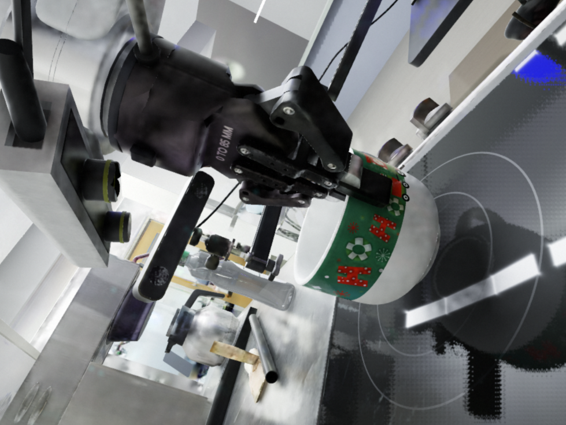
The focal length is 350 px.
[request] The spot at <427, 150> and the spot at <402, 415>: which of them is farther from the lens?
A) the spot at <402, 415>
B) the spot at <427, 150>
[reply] B)
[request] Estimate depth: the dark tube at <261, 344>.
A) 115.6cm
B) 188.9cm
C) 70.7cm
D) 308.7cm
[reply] C)
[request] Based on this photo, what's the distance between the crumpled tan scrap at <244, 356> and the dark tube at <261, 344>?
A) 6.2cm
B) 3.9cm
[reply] B)
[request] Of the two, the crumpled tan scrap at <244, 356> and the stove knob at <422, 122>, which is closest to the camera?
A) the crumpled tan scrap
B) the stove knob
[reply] B)
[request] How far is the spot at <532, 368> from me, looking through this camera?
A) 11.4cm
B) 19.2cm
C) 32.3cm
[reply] B)
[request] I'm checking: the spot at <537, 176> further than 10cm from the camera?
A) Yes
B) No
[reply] A)
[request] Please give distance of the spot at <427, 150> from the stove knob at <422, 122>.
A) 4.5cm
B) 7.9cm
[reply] A)
